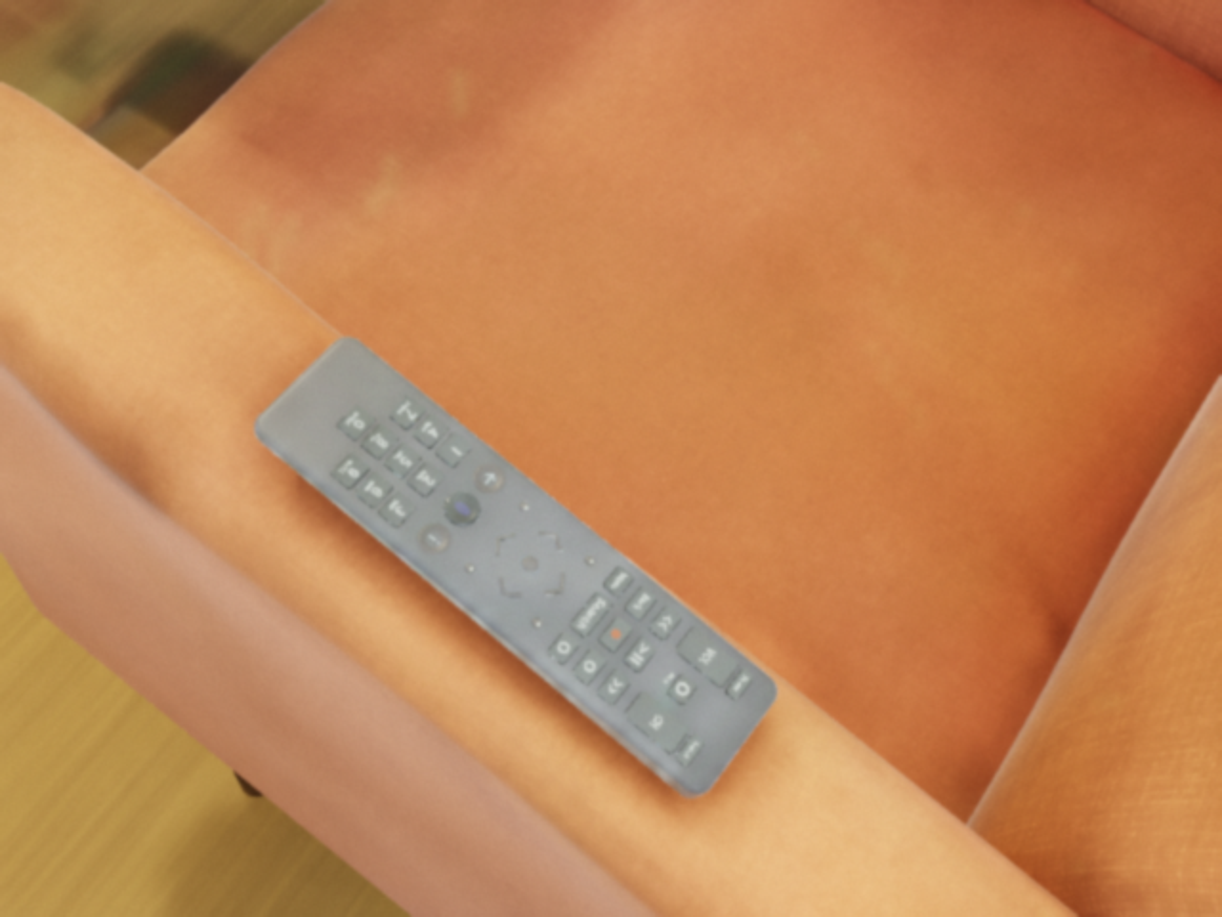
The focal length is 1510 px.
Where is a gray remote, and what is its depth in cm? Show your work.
Position in the image: (598, 618)
Opposite edges: (297, 378), (740, 748)
Size in the image = √((740 - 297)² + (748 - 378)²) = 577 px
Real size ≈ 17.6 cm
Depth = focal length × real size / size in the image = 1510 × 17.6 / 577 = 46.1 cm
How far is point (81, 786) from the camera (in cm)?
112.2
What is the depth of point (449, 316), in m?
0.757
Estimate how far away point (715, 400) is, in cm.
74.8
